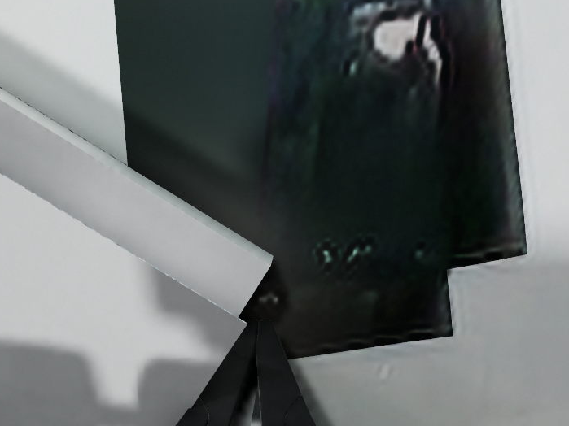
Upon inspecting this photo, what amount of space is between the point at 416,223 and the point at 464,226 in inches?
0.67

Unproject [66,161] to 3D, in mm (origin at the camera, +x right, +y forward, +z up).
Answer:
(-69, 121, 16)

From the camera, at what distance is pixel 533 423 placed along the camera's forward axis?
14.1cm

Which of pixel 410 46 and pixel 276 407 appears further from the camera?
pixel 410 46

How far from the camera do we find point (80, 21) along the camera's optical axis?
132mm

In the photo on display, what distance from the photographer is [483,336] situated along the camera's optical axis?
0.455 ft

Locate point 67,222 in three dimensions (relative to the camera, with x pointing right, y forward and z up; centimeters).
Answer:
(-4.8, 8.5, -0.2)

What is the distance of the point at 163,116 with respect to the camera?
0.440ft

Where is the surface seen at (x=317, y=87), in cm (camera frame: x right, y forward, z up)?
(1.1, 13.2, 4.4)

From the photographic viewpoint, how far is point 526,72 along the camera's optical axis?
130 millimetres

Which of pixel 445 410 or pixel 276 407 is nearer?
pixel 276 407

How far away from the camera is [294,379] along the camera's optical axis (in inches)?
4.10

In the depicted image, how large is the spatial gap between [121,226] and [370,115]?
0.091 metres

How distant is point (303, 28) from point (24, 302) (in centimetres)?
11.6

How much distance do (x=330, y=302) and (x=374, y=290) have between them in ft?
0.054

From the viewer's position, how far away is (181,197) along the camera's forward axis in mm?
137

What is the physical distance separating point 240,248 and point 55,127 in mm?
74

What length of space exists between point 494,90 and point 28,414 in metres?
0.171

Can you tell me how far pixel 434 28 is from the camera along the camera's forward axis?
5.08 inches

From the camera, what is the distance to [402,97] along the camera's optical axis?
0.131 meters
